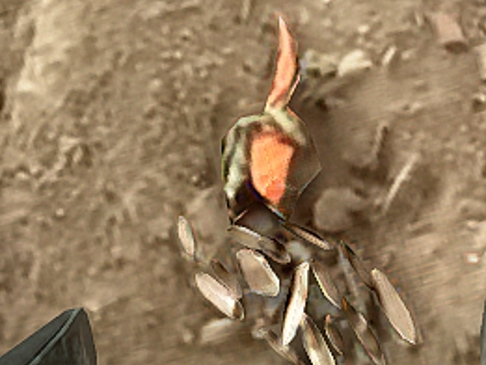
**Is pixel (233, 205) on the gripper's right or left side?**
left

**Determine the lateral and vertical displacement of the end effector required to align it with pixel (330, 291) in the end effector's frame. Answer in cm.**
1.6 to the right; 4.7 down

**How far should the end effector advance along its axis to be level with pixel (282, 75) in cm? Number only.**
9.1

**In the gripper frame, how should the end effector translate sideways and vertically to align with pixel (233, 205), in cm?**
1.4 to the left; 2.2 down

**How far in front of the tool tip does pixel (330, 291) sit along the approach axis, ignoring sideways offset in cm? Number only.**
6.4

